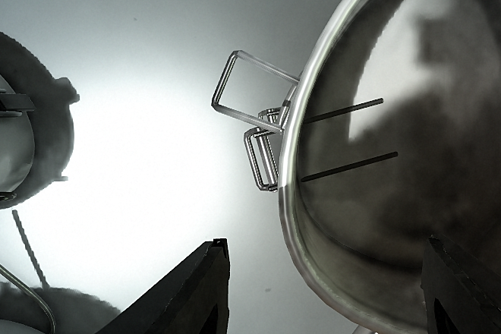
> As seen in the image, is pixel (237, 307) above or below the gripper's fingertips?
Below
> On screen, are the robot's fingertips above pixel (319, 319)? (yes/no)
Yes
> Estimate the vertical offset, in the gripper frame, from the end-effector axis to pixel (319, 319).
Down: 22.7 cm
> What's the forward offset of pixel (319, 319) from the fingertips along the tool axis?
15.8 cm
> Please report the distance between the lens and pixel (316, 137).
19.0 cm
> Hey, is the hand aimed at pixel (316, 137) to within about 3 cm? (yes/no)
Yes
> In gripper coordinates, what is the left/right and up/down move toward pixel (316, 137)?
Left: 0.1 cm; down: 2.0 cm
